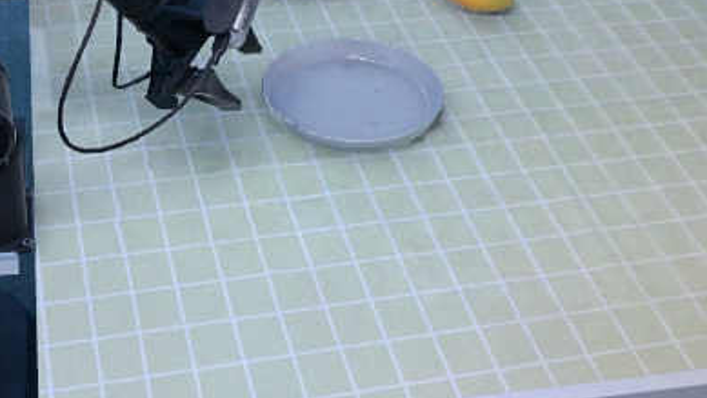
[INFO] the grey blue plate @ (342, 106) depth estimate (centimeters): 119
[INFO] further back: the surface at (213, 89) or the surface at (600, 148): surface at (600, 148)
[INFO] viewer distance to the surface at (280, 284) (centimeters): 99
